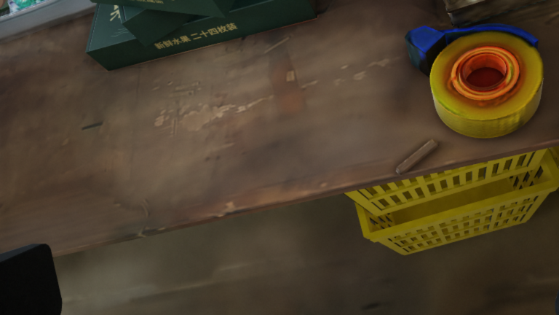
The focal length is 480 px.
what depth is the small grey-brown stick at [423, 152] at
around 63.8 cm

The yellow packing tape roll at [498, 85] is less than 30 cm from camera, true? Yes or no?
no

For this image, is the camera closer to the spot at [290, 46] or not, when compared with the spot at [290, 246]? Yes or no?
yes

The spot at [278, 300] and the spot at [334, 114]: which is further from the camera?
the spot at [278, 300]

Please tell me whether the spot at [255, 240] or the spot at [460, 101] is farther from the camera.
the spot at [255, 240]

